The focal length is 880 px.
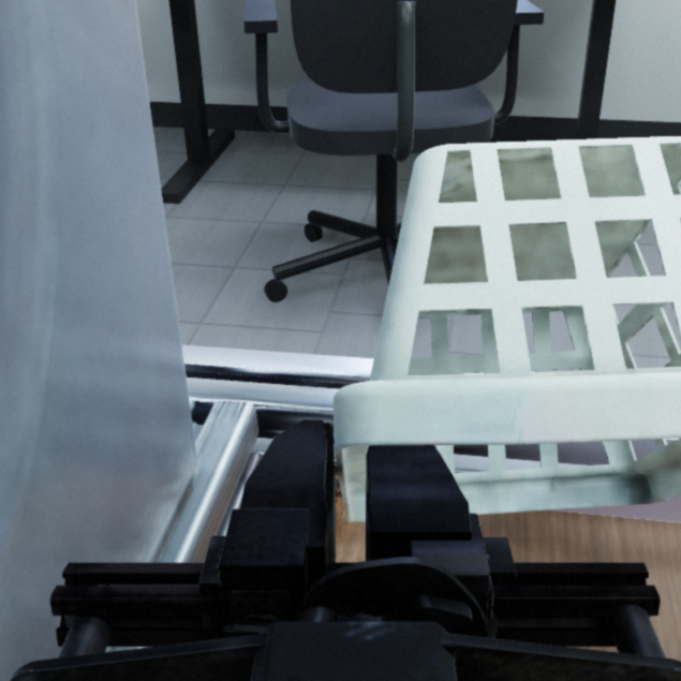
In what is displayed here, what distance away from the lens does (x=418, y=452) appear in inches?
6.60

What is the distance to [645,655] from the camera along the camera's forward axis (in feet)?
0.412

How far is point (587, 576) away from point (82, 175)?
0.132m

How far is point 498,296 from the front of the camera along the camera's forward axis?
0.160 meters

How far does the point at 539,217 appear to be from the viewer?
0.168 metres

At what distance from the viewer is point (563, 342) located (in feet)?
6.758

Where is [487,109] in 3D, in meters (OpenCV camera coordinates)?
(0.340, -0.533, 2.026)

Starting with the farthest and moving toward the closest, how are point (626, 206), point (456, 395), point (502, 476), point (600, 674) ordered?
point (502, 476)
point (626, 206)
point (456, 395)
point (600, 674)

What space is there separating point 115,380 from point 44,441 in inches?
1.40

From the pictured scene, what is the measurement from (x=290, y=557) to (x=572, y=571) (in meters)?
0.048

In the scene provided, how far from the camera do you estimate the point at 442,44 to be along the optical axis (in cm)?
181.3

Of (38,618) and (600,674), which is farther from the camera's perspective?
(38,618)

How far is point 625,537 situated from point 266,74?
1862 mm

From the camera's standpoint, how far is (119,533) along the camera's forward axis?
0.228 m

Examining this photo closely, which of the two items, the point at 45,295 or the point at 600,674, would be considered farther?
the point at 45,295

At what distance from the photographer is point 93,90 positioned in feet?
0.640

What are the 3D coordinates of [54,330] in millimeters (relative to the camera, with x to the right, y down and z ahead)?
(-60, -2, 185)
